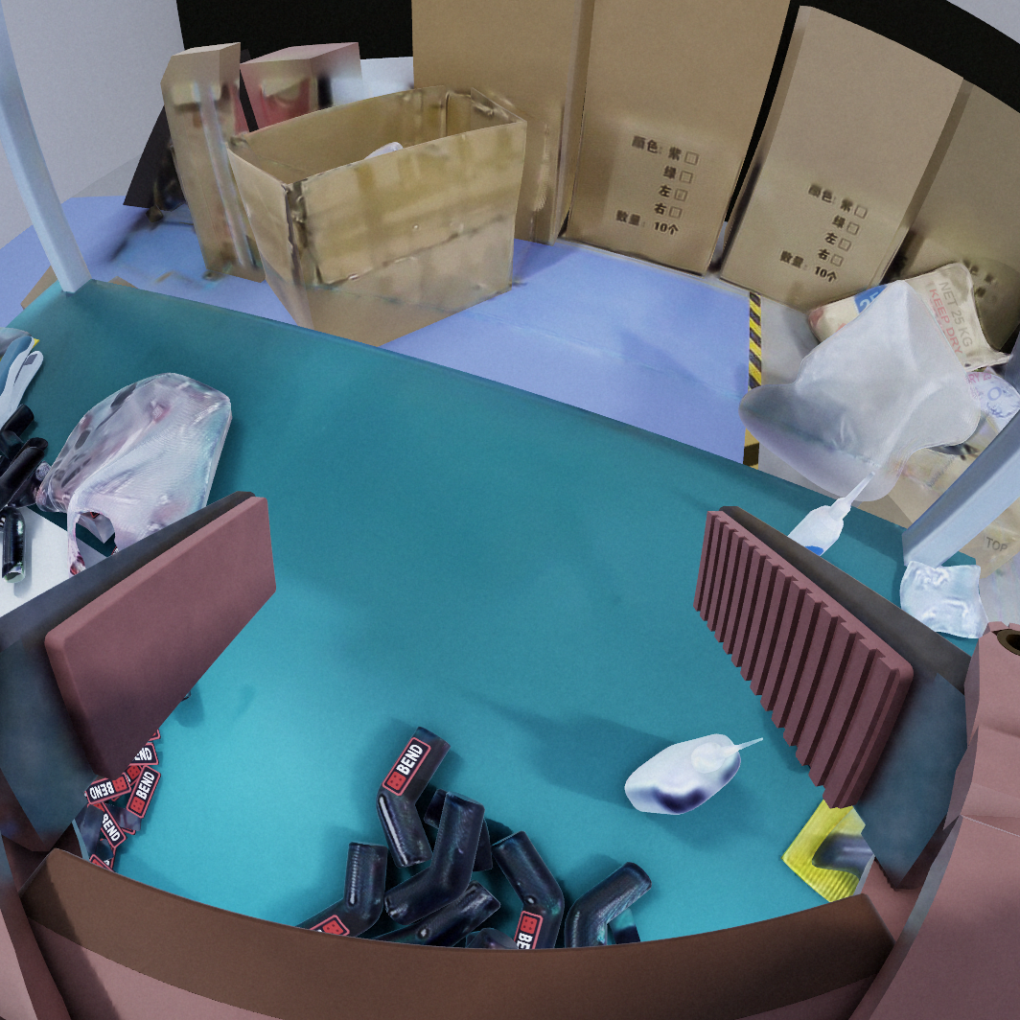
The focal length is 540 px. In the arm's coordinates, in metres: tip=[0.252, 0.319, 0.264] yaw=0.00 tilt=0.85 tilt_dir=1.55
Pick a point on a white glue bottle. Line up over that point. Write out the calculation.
White glue bottle: at (665, 783)
Going straight down, the gripper lands at: (475, 723)
Gap right in the image ≈ 0.095 m
Gap up in the image ≈ -0.042 m
Image right, in the arm's axes = (cos(yaw), sin(yaw)) = (cos(0.00), sin(0.00)) = (1.000, 0.000)
Image up, in the arm's axes = (-sin(yaw), cos(yaw)) = (0.000, 1.000)
Move = gap right × image right + gap up × image up = 0.095 × (1.000, 0.000) + (-0.042) × (0.000, 1.000) = (0.095, -0.042) m
New position = tip + move = (0.252, 0.319) + (0.095, -0.042) = (0.347, 0.277) m
Length of the move = √(0.095² + (-0.042)²) = 0.104 m
Lined up before the move (within 0.02 m)? 0.104 ≥ 0.02, so no
